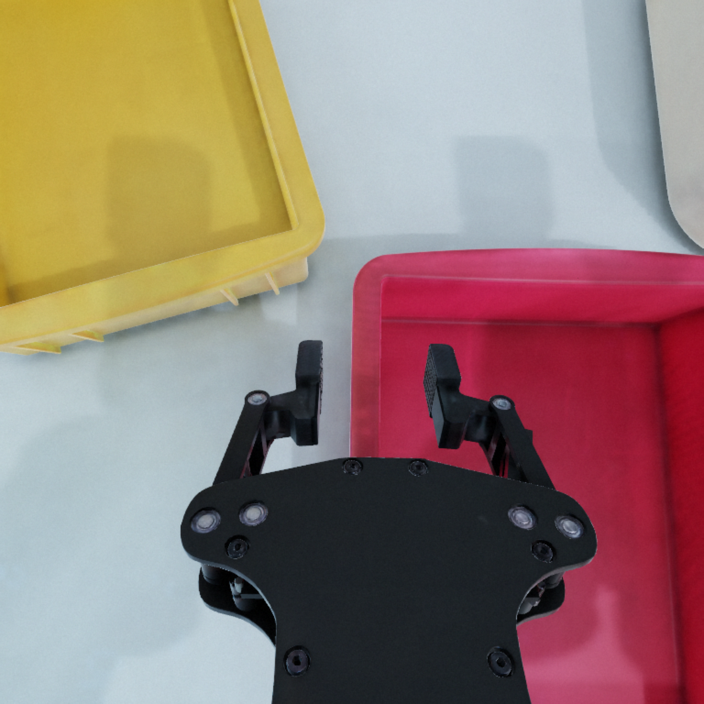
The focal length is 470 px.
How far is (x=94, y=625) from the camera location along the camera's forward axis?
236 mm

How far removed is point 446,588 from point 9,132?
0.323 meters

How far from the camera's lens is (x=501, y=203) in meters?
0.272

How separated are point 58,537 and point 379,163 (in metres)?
0.265

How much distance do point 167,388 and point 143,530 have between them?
0.074 m

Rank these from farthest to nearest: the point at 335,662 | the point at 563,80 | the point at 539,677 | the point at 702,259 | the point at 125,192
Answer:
1. the point at 563,80
2. the point at 125,192
3. the point at 539,677
4. the point at 702,259
5. the point at 335,662

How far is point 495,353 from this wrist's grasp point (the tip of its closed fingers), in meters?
0.115

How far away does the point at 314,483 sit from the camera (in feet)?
0.364

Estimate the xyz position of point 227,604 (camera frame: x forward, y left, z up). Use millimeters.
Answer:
(111, 29, -59)

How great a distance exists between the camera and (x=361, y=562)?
9.6 cm

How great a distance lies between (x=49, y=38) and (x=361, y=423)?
29.2 centimetres

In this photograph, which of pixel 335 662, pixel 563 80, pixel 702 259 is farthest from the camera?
pixel 563 80

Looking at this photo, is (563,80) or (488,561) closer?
(488,561)

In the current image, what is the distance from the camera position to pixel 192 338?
0.257 metres

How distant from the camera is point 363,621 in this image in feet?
0.287

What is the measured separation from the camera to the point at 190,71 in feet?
0.900

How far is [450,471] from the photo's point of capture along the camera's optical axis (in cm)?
11.5

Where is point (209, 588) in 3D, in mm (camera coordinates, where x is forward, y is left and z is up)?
(113, 34, -57)

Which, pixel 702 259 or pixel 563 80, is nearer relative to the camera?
pixel 702 259

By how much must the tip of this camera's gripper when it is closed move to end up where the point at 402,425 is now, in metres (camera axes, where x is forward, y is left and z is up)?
(0.085, -0.019, -0.033)

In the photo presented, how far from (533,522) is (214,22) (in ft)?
1.034

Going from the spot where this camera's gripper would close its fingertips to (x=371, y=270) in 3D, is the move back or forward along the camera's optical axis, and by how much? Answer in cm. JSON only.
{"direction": "forward", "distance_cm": 2.5}

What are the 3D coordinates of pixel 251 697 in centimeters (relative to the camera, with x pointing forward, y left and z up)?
(23.3, 5.0, -17.1)

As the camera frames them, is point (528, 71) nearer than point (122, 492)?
No

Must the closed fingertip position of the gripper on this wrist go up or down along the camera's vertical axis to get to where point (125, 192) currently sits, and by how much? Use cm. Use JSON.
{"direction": "up", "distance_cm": 9.5}

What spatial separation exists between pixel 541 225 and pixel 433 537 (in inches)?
8.79

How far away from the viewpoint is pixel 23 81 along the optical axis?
271mm
